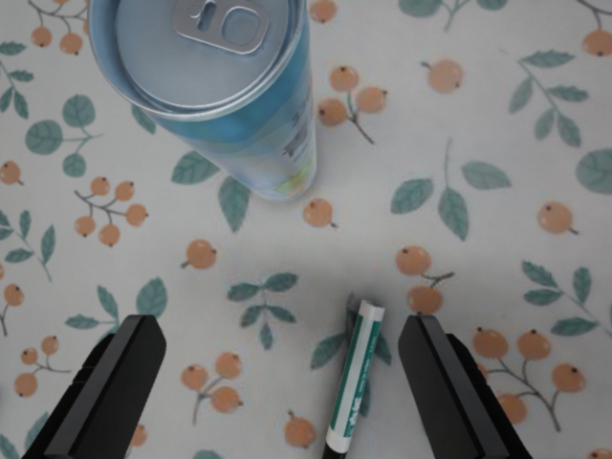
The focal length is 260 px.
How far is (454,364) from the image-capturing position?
74mm

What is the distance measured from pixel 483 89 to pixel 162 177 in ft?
0.840

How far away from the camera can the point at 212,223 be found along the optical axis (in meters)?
0.209

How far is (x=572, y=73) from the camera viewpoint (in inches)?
7.85

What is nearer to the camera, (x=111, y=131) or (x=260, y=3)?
(x=260, y=3)

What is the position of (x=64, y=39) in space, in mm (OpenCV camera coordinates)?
(-215, -169, 221)

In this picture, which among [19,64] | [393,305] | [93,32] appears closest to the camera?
[93,32]

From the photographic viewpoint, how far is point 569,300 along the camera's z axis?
0.194 meters

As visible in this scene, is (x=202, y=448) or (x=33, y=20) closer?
(x=202, y=448)

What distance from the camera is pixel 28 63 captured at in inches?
8.76

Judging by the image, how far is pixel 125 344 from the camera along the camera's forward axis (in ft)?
0.238

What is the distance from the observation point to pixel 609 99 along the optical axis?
0.648 ft

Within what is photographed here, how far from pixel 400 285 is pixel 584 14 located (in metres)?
0.232

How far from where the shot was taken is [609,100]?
197 mm

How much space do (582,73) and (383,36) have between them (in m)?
0.140

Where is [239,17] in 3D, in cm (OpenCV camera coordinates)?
(-1.7, -5.2, 6.4)

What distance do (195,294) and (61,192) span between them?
0.150m
